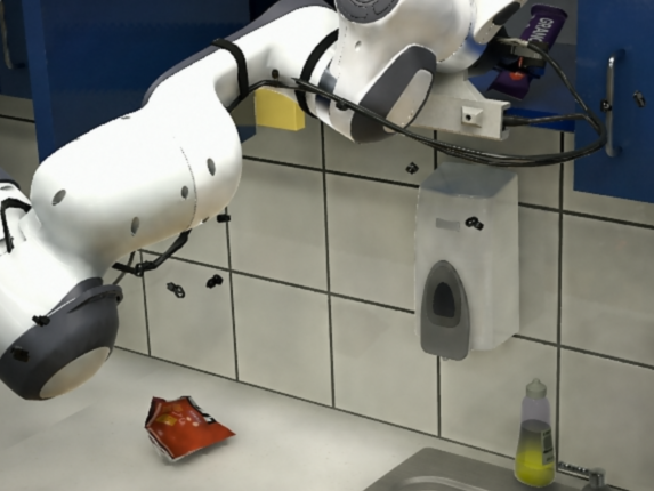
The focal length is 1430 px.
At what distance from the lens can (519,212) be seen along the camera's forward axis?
200.1 centimetres

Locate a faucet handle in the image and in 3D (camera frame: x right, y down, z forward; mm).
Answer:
(599, 479), at (374, 320, 1944)

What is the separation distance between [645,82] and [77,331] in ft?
2.083

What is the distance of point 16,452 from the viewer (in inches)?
87.68

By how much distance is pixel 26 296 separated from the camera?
1.143 m

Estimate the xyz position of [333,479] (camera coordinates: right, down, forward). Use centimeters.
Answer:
(1.0, 34.5, 210.5)

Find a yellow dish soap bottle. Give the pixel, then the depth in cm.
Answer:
(530, 445), 203.1 cm

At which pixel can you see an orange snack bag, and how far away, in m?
(191, 431), 2.179 m

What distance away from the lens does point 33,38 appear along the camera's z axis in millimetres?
1298

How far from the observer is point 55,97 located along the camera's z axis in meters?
1.321

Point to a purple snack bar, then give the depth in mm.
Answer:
(548, 19), 1617 mm

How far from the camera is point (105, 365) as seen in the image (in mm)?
2525

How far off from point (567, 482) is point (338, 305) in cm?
45.5

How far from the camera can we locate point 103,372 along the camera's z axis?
2498mm

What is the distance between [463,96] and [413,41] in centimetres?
12.2

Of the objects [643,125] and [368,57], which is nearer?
[368,57]

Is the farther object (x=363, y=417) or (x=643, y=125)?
(x=363, y=417)

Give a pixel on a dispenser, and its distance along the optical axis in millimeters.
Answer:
[435,333], 2012 millimeters

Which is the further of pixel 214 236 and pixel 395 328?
pixel 214 236

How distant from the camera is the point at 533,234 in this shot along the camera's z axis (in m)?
1.998

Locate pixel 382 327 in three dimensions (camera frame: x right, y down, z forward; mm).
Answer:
(87, 127, 2211)

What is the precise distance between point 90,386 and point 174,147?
1.344m
